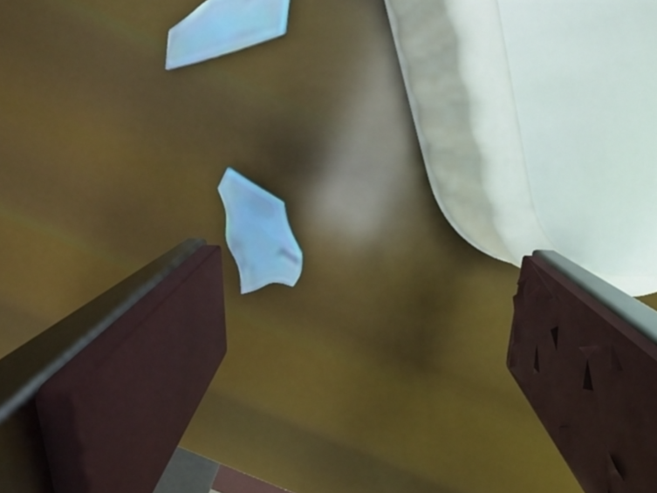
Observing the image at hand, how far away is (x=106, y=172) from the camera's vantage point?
188mm

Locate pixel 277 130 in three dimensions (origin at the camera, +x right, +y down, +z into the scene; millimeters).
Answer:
(-21, -48, 179)

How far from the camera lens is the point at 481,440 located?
21.6 cm

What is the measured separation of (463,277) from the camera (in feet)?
0.63

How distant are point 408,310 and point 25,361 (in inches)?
6.85

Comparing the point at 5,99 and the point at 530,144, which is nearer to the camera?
the point at 530,144

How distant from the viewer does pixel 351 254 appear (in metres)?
0.19

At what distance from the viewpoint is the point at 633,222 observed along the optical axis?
0.12 meters

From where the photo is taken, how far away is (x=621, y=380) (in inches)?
1.79

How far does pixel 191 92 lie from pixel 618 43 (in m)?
0.15

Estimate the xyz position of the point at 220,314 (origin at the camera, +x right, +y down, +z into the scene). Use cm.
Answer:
(-1.9, 1.2, 7.6)

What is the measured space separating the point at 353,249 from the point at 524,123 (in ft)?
0.31

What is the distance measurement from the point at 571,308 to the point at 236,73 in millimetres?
157

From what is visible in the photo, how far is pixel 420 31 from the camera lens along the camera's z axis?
137 mm

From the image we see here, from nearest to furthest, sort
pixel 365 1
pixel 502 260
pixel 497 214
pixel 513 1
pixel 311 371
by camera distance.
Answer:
pixel 513 1 → pixel 497 214 → pixel 365 1 → pixel 502 260 → pixel 311 371

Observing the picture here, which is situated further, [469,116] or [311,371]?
[311,371]

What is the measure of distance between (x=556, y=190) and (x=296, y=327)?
0.421ft

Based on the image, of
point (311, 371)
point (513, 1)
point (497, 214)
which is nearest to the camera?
point (513, 1)

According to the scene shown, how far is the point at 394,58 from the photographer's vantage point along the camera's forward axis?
0.553 ft

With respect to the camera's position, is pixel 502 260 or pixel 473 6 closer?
pixel 473 6

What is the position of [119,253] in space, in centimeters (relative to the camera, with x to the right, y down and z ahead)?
(-9.6, 0.3, 19.8)

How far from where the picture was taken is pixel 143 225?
0.636 feet
